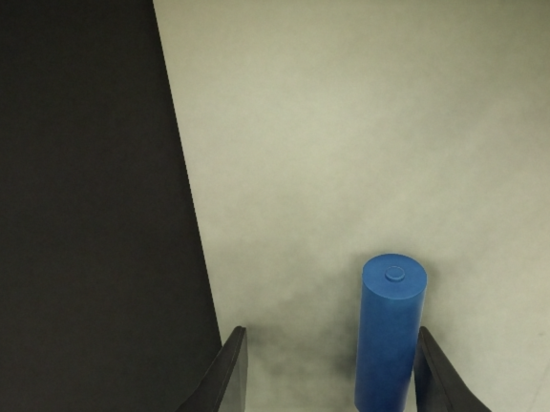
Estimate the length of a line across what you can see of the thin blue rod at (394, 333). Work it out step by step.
Actual span ≈ 1.4 cm
Edges: (358, 331), (418, 335)
Apparent span = sqrt((418 - 358)^2 + (335 - 331)^2) = 60 px
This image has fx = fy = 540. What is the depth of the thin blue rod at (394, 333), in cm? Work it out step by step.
Depth = focal length * actual span / apparent span = 540 * 1.4 / 60 = 12.6 cm
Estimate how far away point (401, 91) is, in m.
0.10
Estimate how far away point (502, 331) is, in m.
0.15
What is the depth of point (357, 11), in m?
0.09
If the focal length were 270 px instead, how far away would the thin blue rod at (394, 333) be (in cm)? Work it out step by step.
Depth = focal length * actual span / apparent span = 270 * 1.4 / 60 = 6.3 cm
